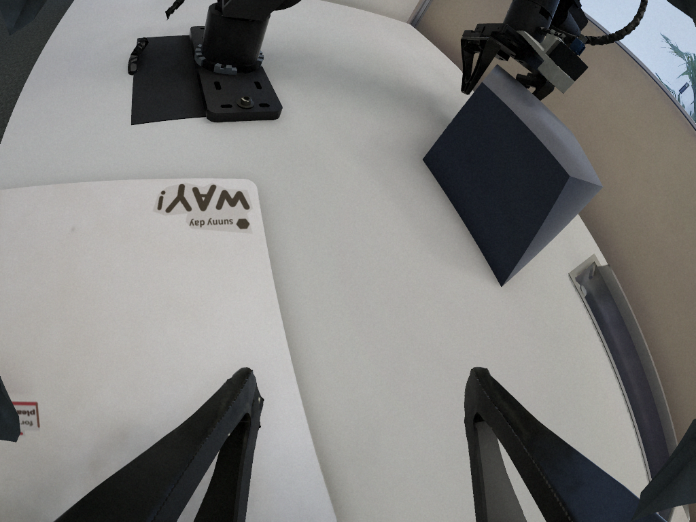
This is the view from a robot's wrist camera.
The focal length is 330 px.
What depth would a depth sensor at the camera report for the dark box at (527, 181)?
=> 24.5 centimetres
Find the distance between the surface at (24, 384) and the camera.
=> 9.6 centimetres
Estimate how far the dark box at (527, 181) lies from the surface at (263, 3) in the physical scene.
=> 27.2 centimetres
If you measured straight from the surface at (24, 384) to the surface at (132, 234) with a ruler, what would you get?
=> 10.5 centimetres
does the surface at (156, 285) exceed 8.7 centimetres in distance from the camera
(yes/no)
=> Yes
dist the surface at (156, 285) to the surface at (499, 27)?
=> 41.1 centimetres
